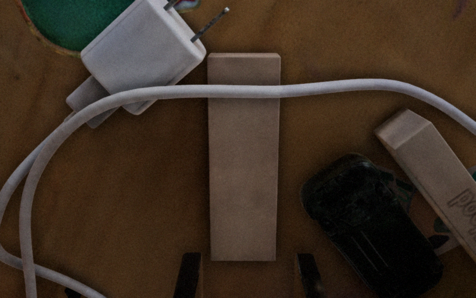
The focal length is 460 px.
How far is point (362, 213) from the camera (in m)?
0.158
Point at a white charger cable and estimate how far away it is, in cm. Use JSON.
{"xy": [34, 159], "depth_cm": 15.8}
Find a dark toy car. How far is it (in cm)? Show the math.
Position in the image: (393, 247)
Opposite edges: (341, 253), (404, 209)
Size in pixels = sqrt((404 - 341)^2 + (253 - 209)^2) = 77 px
Physical size: about 2.7 cm
Distance = focal length * physical size / size in pixels = 460 * 2.7 / 77 = 16.1 cm
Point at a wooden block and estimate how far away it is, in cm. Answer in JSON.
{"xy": [430, 161], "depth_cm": 14.9}
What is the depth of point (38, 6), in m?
0.161
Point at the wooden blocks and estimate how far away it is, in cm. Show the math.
Position in the image: (239, 194)
Opposite edges: (209, 179), (277, 179)
Size in pixels = 277 - 209 = 68 px
Physical size: about 2.4 cm
Distance = focal length * physical size / size in pixels = 460 * 2.4 / 68 = 16.2 cm
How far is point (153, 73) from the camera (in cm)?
13.9
